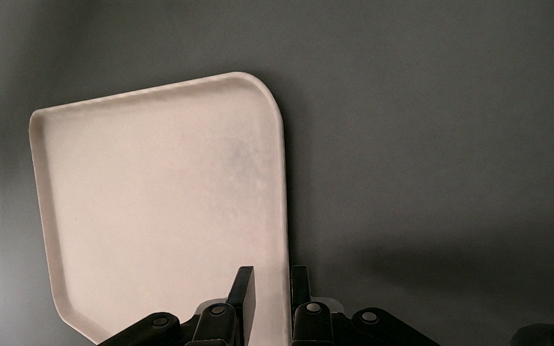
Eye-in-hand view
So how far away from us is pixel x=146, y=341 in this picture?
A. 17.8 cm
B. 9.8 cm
B. 9.8 cm
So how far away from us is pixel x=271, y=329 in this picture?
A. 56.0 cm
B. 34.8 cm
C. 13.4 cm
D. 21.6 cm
D. 21.6 cm
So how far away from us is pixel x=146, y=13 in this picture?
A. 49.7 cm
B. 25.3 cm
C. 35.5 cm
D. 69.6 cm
B. 25.3 cm
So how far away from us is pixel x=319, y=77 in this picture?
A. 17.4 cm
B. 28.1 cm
A. 17.4 cm
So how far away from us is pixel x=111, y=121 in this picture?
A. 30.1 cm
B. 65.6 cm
A. 30.1 cm
